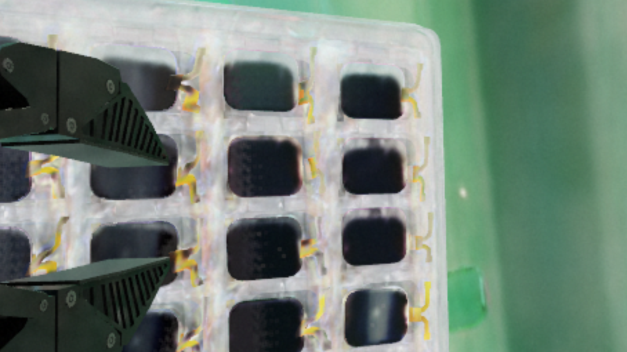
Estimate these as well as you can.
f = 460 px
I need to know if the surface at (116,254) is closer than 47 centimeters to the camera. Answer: Yes.
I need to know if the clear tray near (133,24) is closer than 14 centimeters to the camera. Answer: No.
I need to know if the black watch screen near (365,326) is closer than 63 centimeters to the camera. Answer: Yes.
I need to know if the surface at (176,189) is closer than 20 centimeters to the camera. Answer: No.
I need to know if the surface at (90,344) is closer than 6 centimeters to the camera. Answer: No.
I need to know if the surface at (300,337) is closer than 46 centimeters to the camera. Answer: Yes.
